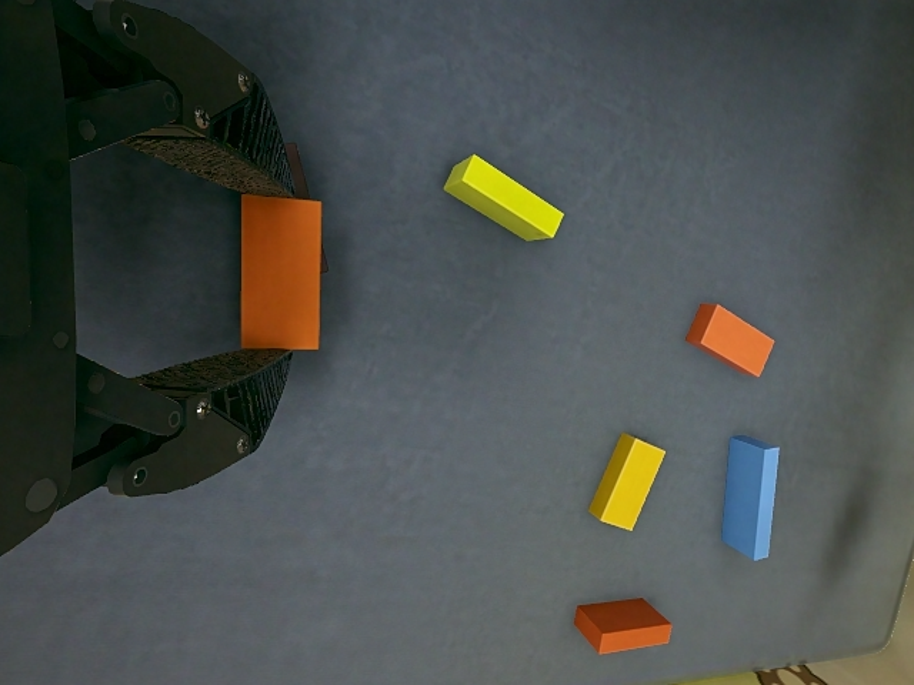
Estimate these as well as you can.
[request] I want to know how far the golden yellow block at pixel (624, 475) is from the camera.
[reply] 30.5 cm
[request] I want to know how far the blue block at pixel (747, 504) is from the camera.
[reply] 34.2 cm
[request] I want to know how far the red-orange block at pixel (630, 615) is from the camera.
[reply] 32.1 cm
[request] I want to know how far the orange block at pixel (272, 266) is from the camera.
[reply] 17.9 cm
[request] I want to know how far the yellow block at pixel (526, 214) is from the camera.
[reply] 24.0 cm
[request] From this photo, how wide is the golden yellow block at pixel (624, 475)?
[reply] 3.1 cm
